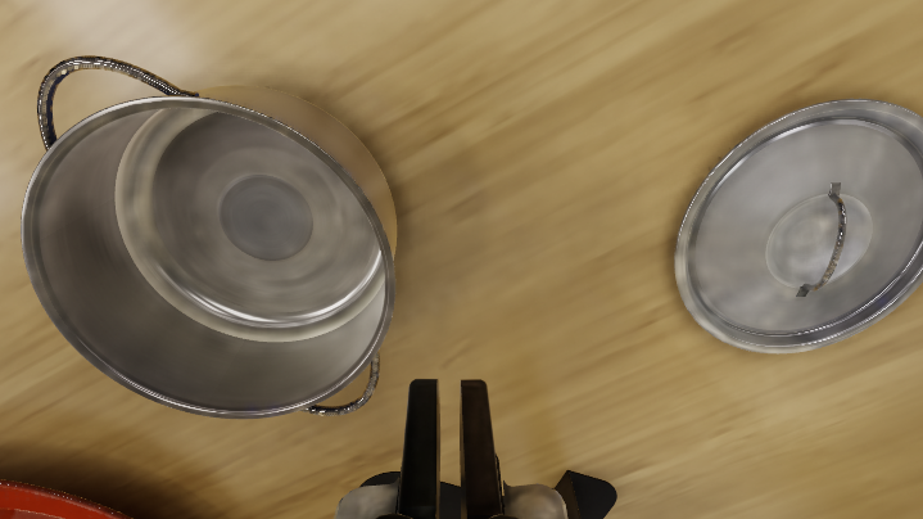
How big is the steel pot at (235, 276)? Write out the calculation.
Physical size ~ 12.2 cm
Opposite edges: (175, 408), (238, 85)
Size in pixels = sqrt((238 - 175)**2 + (408 - 85)**2) = 329 px
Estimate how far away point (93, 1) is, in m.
0.18
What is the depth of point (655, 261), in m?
0.23
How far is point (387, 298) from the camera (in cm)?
17.5
